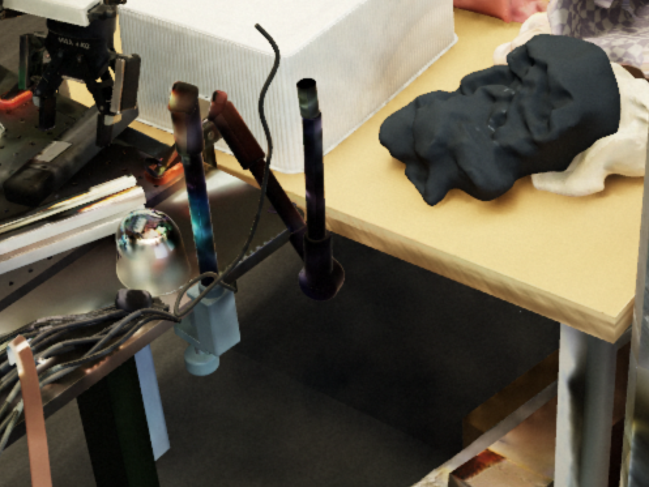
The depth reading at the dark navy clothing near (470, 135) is 5.4ft.
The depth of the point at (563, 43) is 5.6ft.
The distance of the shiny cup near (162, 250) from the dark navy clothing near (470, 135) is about 1.4ft.
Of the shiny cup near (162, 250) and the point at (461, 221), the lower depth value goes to the shiny cup near (162, 250).
